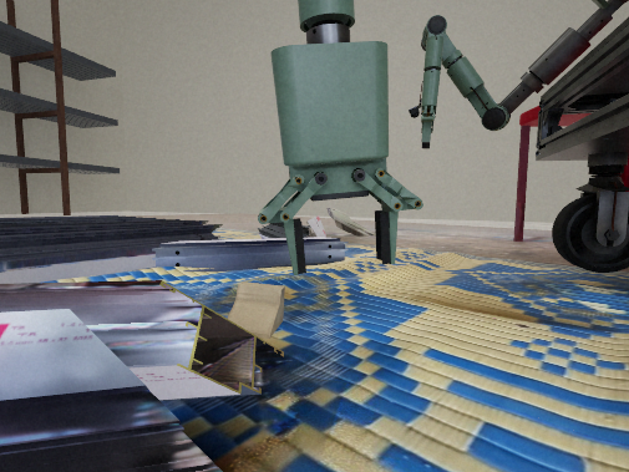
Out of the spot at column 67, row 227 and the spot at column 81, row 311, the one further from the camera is the spot at column 67, row 227.
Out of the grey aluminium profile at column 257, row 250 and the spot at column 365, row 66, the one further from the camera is the grey aluminium profile at column 257, row 250.
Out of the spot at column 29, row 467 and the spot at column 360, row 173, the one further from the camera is the spot at column 360, row 173.
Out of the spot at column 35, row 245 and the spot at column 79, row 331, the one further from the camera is the spot at column 35, row 245.
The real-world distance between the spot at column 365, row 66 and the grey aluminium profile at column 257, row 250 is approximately 17.8 inches.
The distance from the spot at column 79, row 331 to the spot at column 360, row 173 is 9.0 inches.
